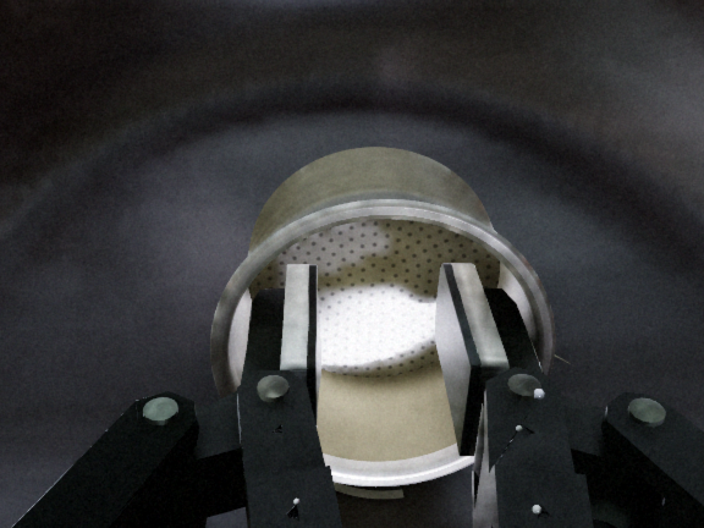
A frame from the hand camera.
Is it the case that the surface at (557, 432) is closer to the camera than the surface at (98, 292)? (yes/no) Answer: Yes
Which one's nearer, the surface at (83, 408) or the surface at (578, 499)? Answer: surface at (578, 499)
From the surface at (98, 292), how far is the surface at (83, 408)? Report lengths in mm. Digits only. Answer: 37
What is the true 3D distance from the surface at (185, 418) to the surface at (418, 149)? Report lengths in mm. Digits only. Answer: 167
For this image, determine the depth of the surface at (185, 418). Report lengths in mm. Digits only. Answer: 131
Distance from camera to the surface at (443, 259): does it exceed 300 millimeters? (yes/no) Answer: No
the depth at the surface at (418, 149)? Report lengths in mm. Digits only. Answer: 277
